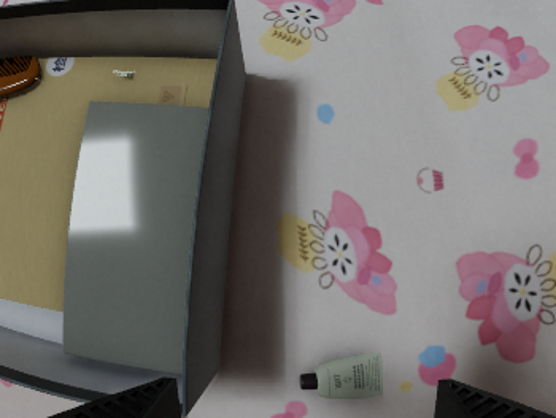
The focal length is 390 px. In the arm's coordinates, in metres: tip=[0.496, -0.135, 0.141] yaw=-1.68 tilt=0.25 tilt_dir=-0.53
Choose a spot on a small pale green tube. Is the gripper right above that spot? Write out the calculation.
Small pale green tube: at (366, 377)
Going straight down, the gripper lands at: (288, 339)
Offset right in the picture ≈ 0.056 m
Offset up in the picture ≈ -0.028 m
Picture right, in the arm's axes = (cos(yaw), sin(yaw)) = (cos(-1.68), sin(-1.68)) = (-0.109, -0.994)
Picture up, in the arm's axes = (-sin(yaw), cos(yaw)) = (0.994, -0.109)
Move = offset right × picture right + offset up × picture up = 0.056 × (-0.109, -0.994) + (-0.028) × (0.994, -0.109) = (-0.034, -0.053) m
New position = tip + move = (0.496, -0.135) + (-0.034, -0.053) = (0.462, -0.188) m
Length of the move = √((-0.034)² + (-0.053)²) = 0.063 m
Lined up (within 0.02 m)? 0.063 ≥ 0.02, so no
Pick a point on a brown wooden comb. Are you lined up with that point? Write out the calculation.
Brown wooden comb: at (27, 72)
Going straight down, the gripper lands at: (288, 339)
Offset right in the picture ≈ -0.224 m
Offset up in the picture ≈ 0.194 m
Picture right, in the arm's axes = (cos(yaw), sin(yaw)) = (cos(-1.68), sin(-1.68)) = (-0.109, -0.994)
Picture up, in the arm's axes = (-sin(yaw), cos(yaw)) = (0.994, -0.109)
Move = offset right × picture right + offset up × picture up = -0.224 × (-0.109, -0.994) + 0.194 × (0.994, -0.109) = (0.217, 0.202) m
New position = tip + move = (0.496, -0.135) + (0.217, 0.202) = (0.713, 0.067) m
Length of the move = √(0.217² + 0.202²) = 0.296 m
Lined up (within 0.02 m)? 0.296 ≥ 0.02, so no
